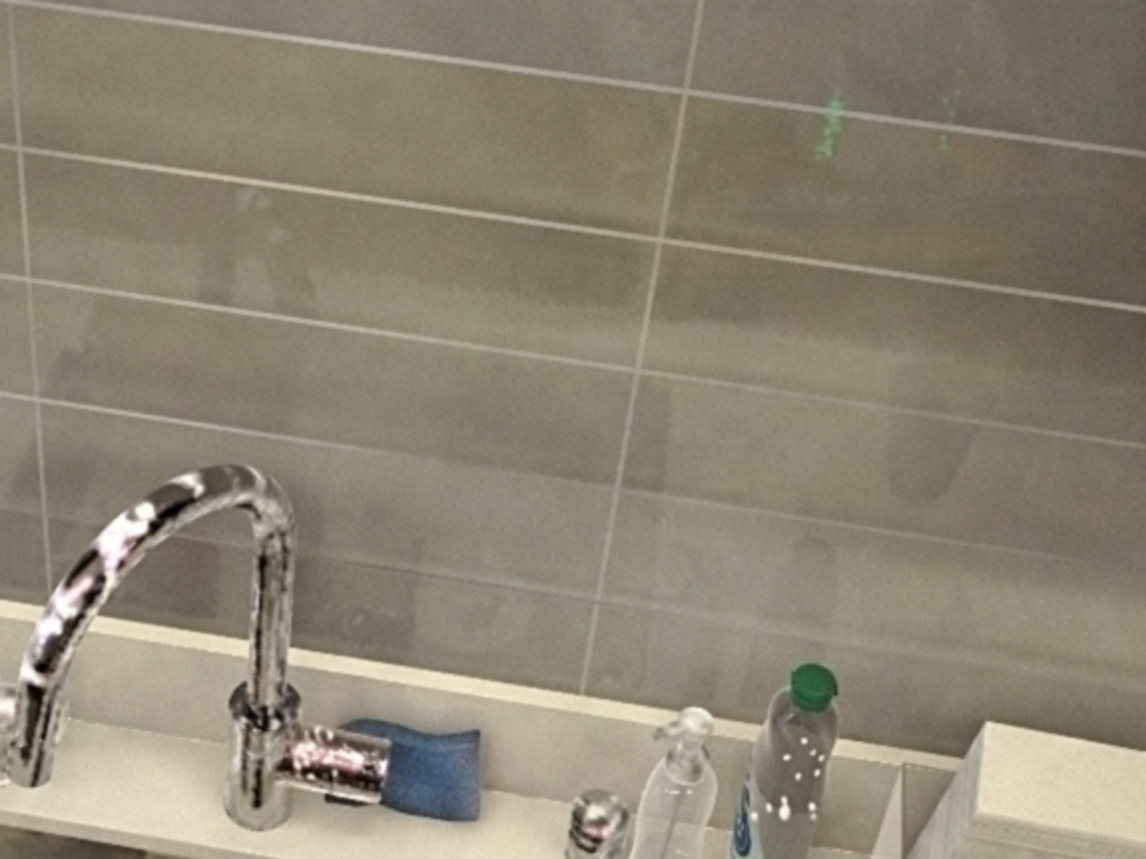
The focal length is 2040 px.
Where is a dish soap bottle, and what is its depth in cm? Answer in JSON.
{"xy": [782, 794], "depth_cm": 137.4}
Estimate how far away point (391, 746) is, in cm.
150.7
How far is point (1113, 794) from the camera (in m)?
1.346
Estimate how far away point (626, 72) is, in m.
1.167
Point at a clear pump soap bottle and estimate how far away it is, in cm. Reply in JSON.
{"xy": [676, 854], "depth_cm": 141.2}
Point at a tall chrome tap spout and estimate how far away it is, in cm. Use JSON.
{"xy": [270, 557], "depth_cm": 135.0}
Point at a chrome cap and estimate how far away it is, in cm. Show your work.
Location: (598, 842)
Opposite edges: (568, 830), (625, 839)
Size in the image = sqrt((625 - 568)^2 + (839 - 830)^2) = 58 px
Real size ≈ 4.1 cm
Distance = focal length * real size / size in the image = 2040 * 4.1 / 58 = 144.2 cm
